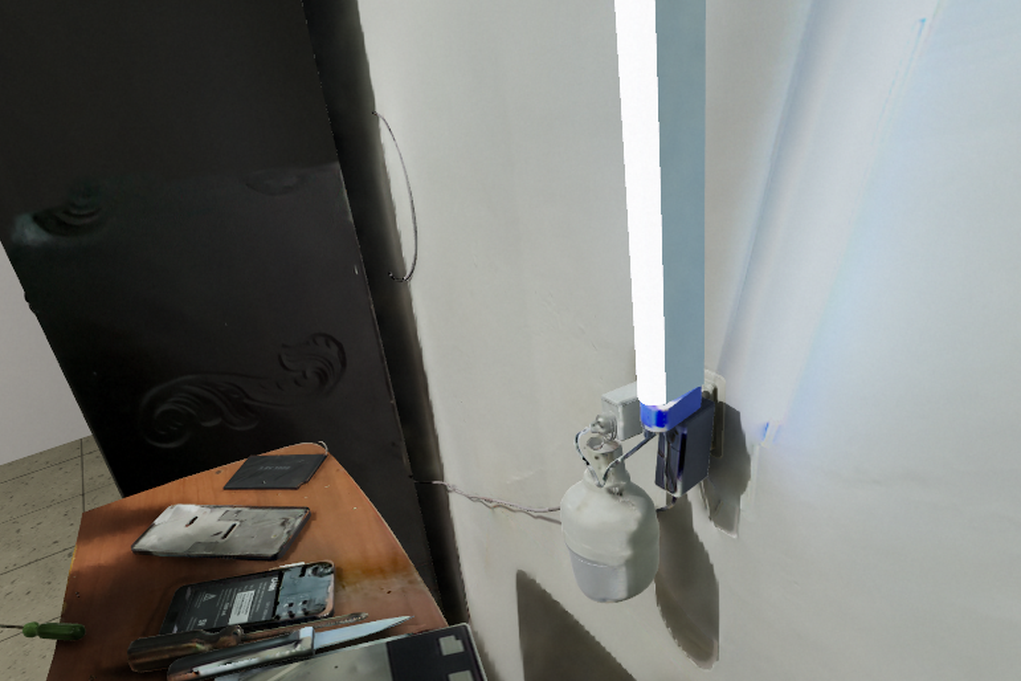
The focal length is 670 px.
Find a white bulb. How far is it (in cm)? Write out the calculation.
Location: (601, 545)
Edge pixels: (565, 545), (657, 520)
Apparent size = √((657 - 565)² + (545 - 520)²) = 95 px
Actual size ≈ 7.2 cm
Depth = focal length × actual size / apparent size = 670 × 7.2 / 95 = 50.8 cm
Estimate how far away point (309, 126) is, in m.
0.793
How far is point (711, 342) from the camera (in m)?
0.445
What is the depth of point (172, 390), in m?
0.836
